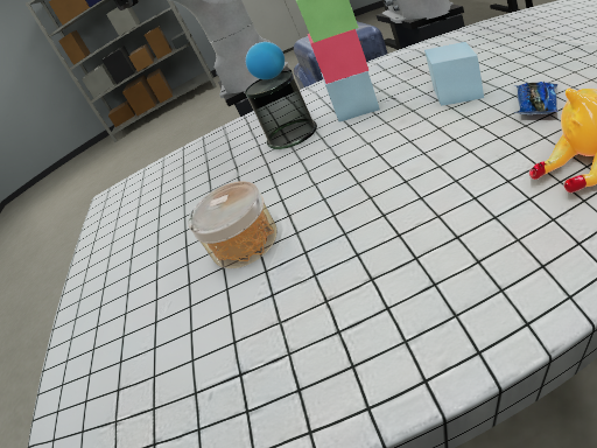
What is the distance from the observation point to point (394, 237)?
0.406 m

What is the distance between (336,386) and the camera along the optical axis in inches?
11.99

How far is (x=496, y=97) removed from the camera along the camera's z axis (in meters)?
0.542

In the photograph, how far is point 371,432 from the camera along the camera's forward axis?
26.4 cm

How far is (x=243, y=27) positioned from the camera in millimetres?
833

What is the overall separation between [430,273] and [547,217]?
13.7 centimetres

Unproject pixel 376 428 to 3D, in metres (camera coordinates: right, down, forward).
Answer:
(0.059, 0.148, 0.265)

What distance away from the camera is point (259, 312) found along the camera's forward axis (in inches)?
15.52

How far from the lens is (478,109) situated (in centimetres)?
53.4

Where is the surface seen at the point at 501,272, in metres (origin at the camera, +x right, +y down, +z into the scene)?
(0.181, 0.040, 0.327)

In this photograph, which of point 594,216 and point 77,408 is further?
point 77,408

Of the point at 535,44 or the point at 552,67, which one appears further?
the point at 535,44

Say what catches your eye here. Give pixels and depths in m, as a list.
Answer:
- orange rubber chicken (585,109): 0.350 m
- blue ball (269,57): 0.582 m
- green cube (328,11): 0.529 m
- pink cube (348,58): 0.576 m
- light blue cube (448,86): 0.551 m
- dark cylinder (271,106): 0.594 m

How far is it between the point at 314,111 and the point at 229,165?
0.599ft

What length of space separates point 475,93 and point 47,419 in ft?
2.388

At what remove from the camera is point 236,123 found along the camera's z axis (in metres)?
0.806

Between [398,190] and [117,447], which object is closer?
[117,447]

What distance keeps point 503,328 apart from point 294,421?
0.600ft
